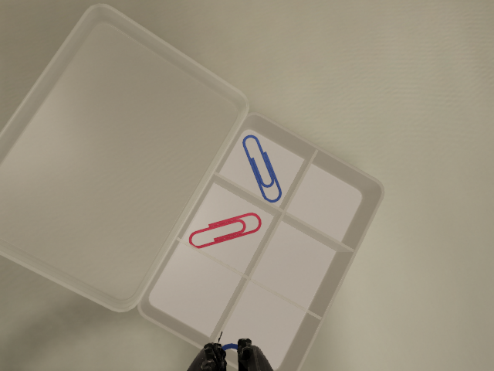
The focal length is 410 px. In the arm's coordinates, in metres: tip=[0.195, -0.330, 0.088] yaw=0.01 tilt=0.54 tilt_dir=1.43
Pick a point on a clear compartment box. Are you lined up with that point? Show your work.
Clear compartment box: pixel (75, 217)
Going straight down, the gripper lands at: (221, 330)
Error right in the image: about -0.048 m
Error up in the image: about 0.036 m
Image right, in the arm's axes = (cos(yaw), sin(yaw)) = (cos(0.01), sin(0.01)) = (1.000, 0.010)
Image up, in the arm's axes = (-sin(yaw), cos(yaw)) = (-0.010, 1.000)
Move = error right * image right + error up * image up = -0.048 * (1.000, 0.010) + 0.036 * (-0.010, 1.000) = (-0.048, 0.036) m
Target = tip + move = (0.195, -0.330) + (-0.048, 0.036) = (0.147, -0.294) m
Distance to move = sqrt((-0.048)^2 + 0.036^2) = 0.060 m
Lined up (within 0.02 m)? 0.060 >= 0.02, so no
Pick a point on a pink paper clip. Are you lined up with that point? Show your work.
Pink paper clip: pixel (233, 221)
Going straight down, the gripper lands at: (221, 330)
Error right in the image: about 0.005 m
Error up in the image: about 0.037 m
Image right, in the arm's axes = (cos(yaw), sin(yaw)) = (cos(0.01), sin(0.01)) = (1.000, 0.010)
Image up, in the arm's axes = (-sin(yaw), cos(yaw)) = (-0.010, 1.000)
Move = error right * image right + error up * image up = 0.005 * (1.000, 0.010) + 0.037 * (-0.010, 1.000) = (0.005, 0.037) m
Target = tip + move = (0.195, -0.330) + (0.005, 0.037) = (0.200, -0.293) m
Distance to move = sqrt(0.005^2 + 0.037^2) = 0.037 m
Lined up (within 0.02 m)? 0.037 >= 0.02, so no
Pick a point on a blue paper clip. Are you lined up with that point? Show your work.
Blue paper clip: pixel (272, 175)
Going straight down, the gripper lands at: (221, 330)
Error right in the image: about 0.021 m
Error up in the image: about 0.055 m
Image right, in the arm's axes = (cos(yaw), sin(yaw)) = (cos(0.01), sin(0.01)) = (1.000, 0.010)
Image up, in the arm's axes = (-sin(yaw), cos(yaw)) = (-0.010, 1.000)
Move = error right * image right + error up * image up = 0.021 * (1.000, 0.010) + 0.055 * (-0.010, 1.000) = (0.020, 0.055) m
Target = tip + move = (0.195, -0.330) + (0.020, 0.055) = (0.215, -0.275) m
Distance to move = sqrt(0.020^2 + 0.055^2) = 0.059 m
Lined up (within 0.02 m)? 0.059 >= 0.02, so no
